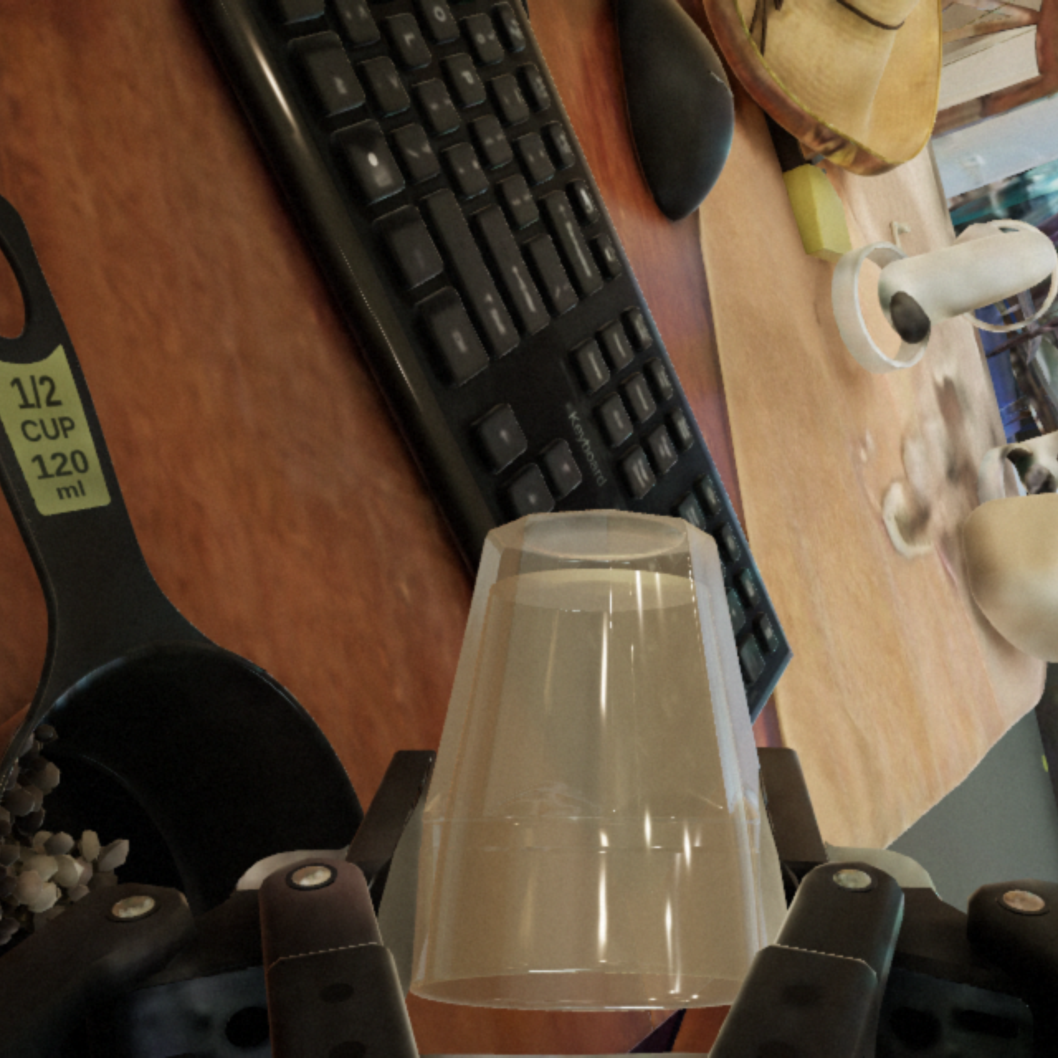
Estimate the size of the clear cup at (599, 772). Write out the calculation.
Real size ≈ 6.4 cm
Edge pixels: (585, 1011), (616, 510)
Size in pixels = √((616 - 585)² + (1011 - 510)²) = 502 px
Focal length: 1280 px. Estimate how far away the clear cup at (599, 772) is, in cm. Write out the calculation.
Distance = focal length · real size / size in pixels = 1280 · 6.4 / 502 = 16.3 cm
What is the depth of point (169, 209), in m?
0.286
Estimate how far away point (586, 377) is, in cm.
39.9
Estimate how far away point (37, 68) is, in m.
0.262
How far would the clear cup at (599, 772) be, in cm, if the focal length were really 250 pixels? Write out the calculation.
Distance = focal length · real size / size in pixels = 250 · 6.4 / 502 = 3.2 cm
